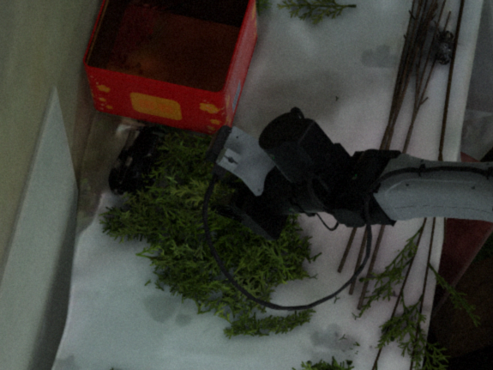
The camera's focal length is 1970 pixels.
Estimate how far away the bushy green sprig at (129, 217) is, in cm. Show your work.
Real size ≈ 6.7 cm
Edge pixels: (107, 225), (155, 208)
Apparent size = √((155 - 107)² + (225 - 208)²) = 51 px
Distance = focal length × real size / apparent size = 1970 × 6.7 / 51 = 258.8 cm
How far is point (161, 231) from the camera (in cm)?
253.5
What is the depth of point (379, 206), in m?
2.190
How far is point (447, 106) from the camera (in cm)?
261.2
